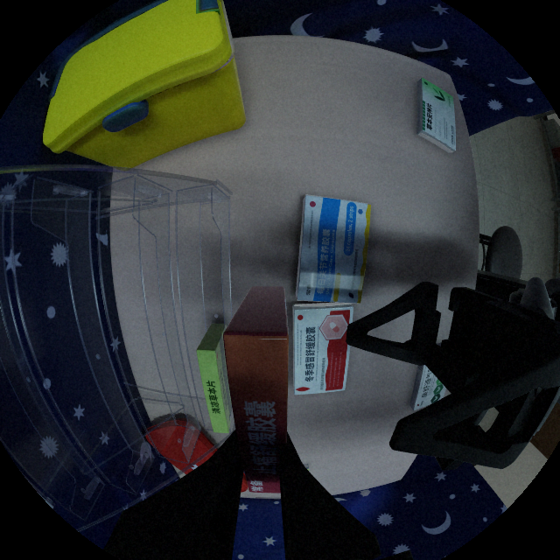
[request] What vertical correction in the tool frame aligns the tool tip with the yellow medicine box at (183, 47)?
[reply] up 25.6 cm
[request] what's the in-plane offset to the clear acrylic rack at (52, 308) from the tool tip's line
[reply] left 17.9 cm, up 5.1 cm
[request] From the fingertips, how far forward (along the gripper axis) is the clear acrylic rack at (52, 308)?
[reply] 2.9 cm
[request] Along the gripper's forward direction, how far do the fingertips have left to the yellow medicine box at (183, 47)?
[reply] 4.2 cm
[request] In which direction and by how much should the end effector translate sideways to align with the yellow medicine box at (183, 47)?
[reply] left 6.6 cm
